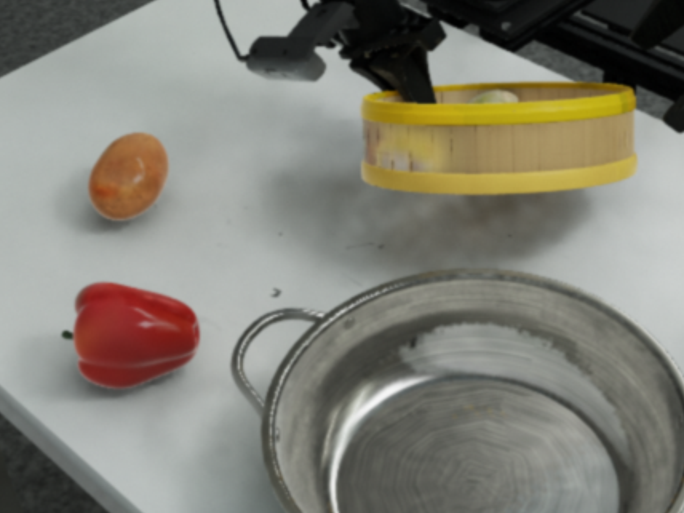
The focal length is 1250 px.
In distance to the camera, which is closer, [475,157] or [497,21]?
[475,157]

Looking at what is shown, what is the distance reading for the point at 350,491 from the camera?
2.777ft

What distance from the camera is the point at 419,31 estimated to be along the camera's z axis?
3.242 feet

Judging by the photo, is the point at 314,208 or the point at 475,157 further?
the point at 314,208

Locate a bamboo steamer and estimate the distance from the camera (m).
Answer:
[518,146], 0.895 m

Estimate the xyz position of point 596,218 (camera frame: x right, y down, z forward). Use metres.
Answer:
(0.215, -0.032, 1.044)

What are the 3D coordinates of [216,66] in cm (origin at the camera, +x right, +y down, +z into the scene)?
(-12.6, -19.1, 125.1)

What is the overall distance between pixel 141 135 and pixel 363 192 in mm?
198

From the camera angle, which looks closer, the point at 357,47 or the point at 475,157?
the point at 475,157

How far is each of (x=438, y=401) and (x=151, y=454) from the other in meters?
0.207

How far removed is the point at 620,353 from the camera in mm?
865

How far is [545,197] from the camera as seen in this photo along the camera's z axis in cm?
106.8

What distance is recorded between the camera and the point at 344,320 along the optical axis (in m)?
0.878

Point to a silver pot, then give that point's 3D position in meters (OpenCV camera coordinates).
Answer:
[387, 459], at (0.032, 0.140, 0.865)

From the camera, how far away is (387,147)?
0.945m

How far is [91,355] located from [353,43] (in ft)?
1.116

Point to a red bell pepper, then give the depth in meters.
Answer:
(125, 326), 0.883 meters

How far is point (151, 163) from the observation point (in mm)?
1053

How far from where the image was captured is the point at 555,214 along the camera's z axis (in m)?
1.050

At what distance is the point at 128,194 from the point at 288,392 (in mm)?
282

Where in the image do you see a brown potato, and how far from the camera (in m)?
[123, 170], 1.040 m
